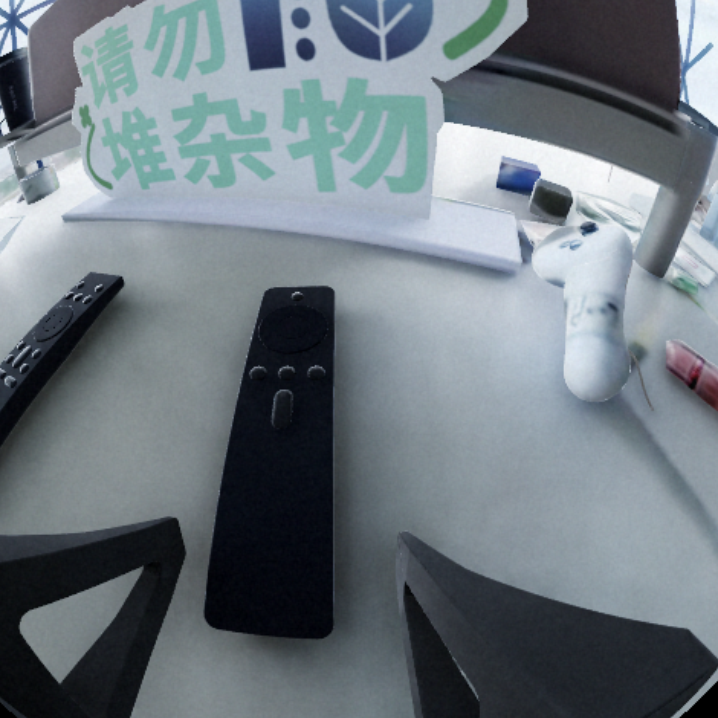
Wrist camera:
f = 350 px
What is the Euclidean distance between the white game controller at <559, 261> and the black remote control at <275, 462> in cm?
about 18.7 cm
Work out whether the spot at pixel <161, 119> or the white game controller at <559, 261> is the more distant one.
the spot at pixel <161, 119>
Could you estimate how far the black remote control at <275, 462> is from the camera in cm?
about 10.8 cm
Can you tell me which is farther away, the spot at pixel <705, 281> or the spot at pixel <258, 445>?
the spot at pixel <705, 281>
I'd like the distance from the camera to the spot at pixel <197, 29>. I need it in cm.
about 15.2 cm
